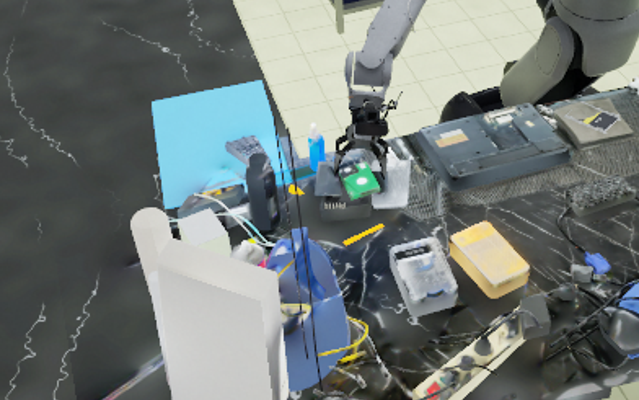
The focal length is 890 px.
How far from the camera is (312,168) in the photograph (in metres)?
2.092

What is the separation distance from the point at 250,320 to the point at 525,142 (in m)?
0.993

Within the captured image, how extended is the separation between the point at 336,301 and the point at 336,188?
41.3cm

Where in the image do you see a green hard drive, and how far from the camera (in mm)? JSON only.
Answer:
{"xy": [356, 175], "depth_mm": 1977}

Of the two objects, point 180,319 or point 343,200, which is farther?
point 343,200

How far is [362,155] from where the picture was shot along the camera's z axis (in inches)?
83.37

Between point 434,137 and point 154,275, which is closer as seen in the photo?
point 154,275

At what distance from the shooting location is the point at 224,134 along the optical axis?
2.224 m

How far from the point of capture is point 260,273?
4.361ft

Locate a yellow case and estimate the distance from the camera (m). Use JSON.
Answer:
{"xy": [475, 240], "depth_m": 1.814}

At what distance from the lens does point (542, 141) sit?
6.699 ft

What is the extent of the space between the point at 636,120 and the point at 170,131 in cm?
114.8

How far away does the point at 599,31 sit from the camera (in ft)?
7.753

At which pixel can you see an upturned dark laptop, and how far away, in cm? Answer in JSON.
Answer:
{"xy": [524, 133], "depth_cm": 208.5}

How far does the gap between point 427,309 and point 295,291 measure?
0.261 metres

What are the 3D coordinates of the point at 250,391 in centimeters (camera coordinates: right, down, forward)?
(-11.5, 31.6, 146.2)

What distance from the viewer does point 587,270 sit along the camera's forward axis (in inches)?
69.23

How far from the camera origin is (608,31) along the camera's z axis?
2.363m

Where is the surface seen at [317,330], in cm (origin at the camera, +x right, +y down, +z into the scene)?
(-0.5, 23.7, 160.5)

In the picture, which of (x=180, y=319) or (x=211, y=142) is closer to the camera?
(x=180, y=319)
